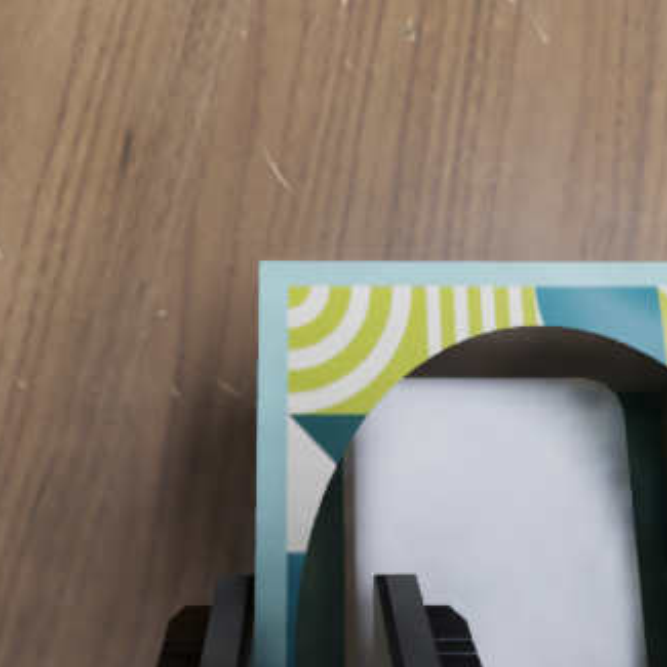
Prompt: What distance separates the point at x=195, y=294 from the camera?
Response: 31.5 cm, roughly.

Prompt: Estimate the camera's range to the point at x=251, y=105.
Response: I'd say 32.8 cm.

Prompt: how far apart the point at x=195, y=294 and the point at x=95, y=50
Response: That's roughly 8.7 cm.

